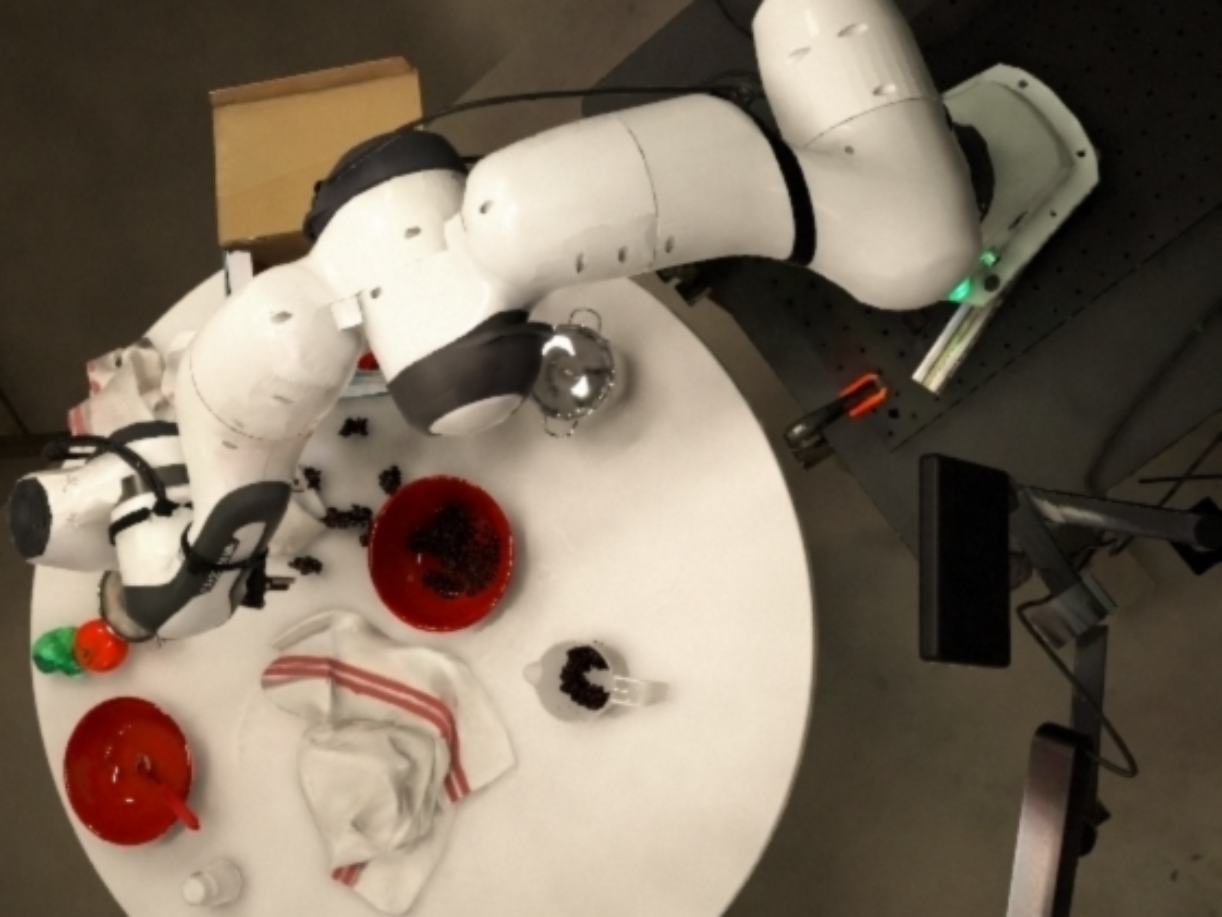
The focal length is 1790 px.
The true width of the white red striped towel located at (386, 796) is 0.2 meters.
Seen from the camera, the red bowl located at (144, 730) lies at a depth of 2.0 meters.
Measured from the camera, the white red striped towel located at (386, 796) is 1.9 meters away.
